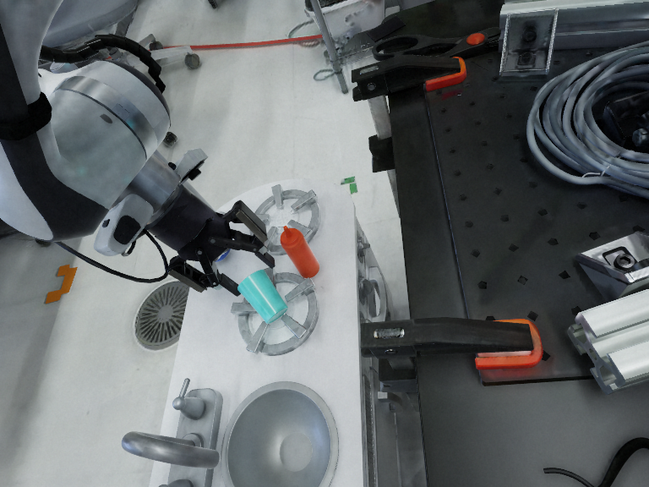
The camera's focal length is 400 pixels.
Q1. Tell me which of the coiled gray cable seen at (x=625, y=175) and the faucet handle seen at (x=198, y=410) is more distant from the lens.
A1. The faucet handle sits farther back.

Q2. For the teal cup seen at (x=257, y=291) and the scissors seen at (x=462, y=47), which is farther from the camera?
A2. It would be the teal cup.

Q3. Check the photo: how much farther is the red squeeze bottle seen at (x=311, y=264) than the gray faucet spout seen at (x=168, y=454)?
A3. By about 0.214 metres.

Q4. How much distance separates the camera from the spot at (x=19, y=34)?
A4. The camera is 0.221 metres from the spot at (x=19, y=34).

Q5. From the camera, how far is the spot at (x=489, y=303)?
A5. It's about 0.271 metres away.

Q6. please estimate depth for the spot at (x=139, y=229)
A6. Maybe 0.461 metres.

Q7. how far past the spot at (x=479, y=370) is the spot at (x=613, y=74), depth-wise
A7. It's 0.045 metres deeper.

